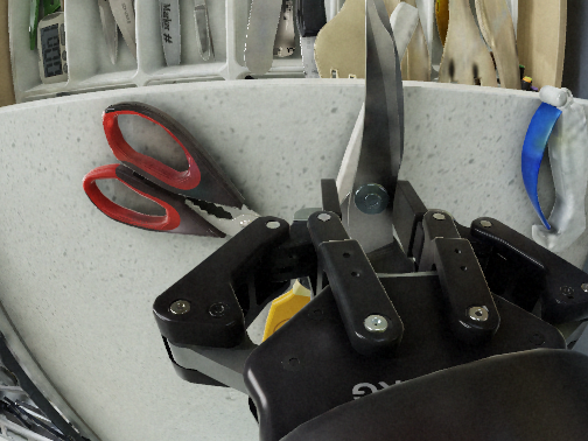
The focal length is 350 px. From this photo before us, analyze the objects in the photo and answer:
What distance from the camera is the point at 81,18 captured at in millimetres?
285

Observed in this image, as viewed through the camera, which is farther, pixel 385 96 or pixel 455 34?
pixel 455 34

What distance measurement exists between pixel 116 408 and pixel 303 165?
0.456m

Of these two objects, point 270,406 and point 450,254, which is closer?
point 270,406

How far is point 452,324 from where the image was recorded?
7.5cm

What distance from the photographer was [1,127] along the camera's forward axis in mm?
216

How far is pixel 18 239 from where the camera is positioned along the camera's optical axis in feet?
0.889

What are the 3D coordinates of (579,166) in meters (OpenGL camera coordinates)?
(0.210, 0.033, -0.191)

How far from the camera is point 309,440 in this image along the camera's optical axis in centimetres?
4.2

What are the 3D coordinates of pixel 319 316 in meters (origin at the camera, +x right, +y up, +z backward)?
(0.006, -0.024, -0.084)

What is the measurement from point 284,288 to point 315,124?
0.396ft

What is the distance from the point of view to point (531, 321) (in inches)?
2.97

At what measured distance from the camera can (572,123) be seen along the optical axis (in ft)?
0.576

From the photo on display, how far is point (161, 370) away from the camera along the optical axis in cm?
34.5

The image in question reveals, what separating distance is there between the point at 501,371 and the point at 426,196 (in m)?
0.210

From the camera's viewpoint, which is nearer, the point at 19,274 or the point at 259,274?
the point at 259,274

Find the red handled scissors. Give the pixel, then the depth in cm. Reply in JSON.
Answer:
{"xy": [204, 175], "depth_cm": 21.2}

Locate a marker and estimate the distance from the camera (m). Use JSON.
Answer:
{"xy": [172, 30], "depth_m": 0.299}
